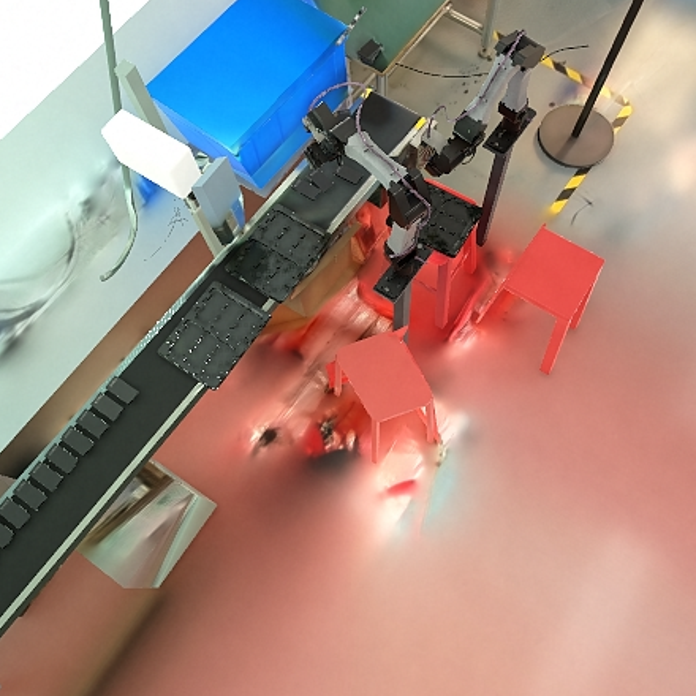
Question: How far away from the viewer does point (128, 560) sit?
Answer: 7.1 feet

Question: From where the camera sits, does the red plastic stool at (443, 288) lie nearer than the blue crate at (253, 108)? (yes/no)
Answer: no

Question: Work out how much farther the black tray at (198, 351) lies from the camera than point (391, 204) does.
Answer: 1.2 feet

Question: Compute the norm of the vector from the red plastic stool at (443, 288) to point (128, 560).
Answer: 4.7 feet

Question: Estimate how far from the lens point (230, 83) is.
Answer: 6.9 feet

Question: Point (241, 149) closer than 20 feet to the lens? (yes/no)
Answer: yes

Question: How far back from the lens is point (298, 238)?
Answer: 6.7 feet

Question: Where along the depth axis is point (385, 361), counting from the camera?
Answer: 7.0 feet

